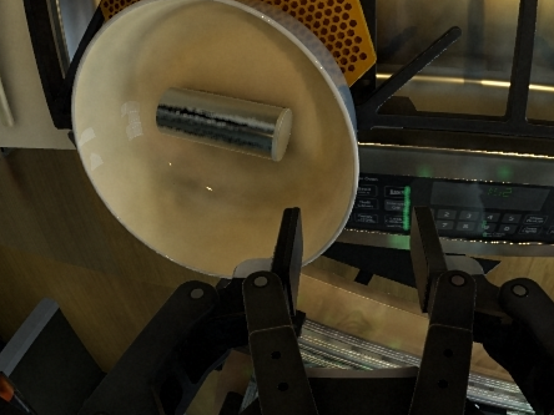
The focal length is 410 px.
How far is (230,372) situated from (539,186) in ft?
1.739

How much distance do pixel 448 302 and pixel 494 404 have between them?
1.539 ft

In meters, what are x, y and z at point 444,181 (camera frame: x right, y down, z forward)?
(0.125, -0.019, 0.291)

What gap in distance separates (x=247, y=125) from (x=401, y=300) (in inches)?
12.14

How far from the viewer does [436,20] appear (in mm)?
269

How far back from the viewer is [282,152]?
256 millimetres

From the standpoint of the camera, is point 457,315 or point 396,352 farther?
point 396,352

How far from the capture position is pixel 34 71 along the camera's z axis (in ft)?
1.228

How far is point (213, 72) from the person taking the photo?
10.10 inches

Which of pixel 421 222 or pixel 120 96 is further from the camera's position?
pixel 120 96

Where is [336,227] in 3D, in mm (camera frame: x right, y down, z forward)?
(32, 11, 223)

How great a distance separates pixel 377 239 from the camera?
14.85 inches

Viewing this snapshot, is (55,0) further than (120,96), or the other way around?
(55,0)

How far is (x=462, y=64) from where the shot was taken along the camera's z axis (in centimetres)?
28.1

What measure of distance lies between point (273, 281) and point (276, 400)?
4.2 centimetres

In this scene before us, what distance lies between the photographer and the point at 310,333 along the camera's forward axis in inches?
19.13

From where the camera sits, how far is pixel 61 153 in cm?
176.3

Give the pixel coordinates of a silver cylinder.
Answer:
(226, 132)
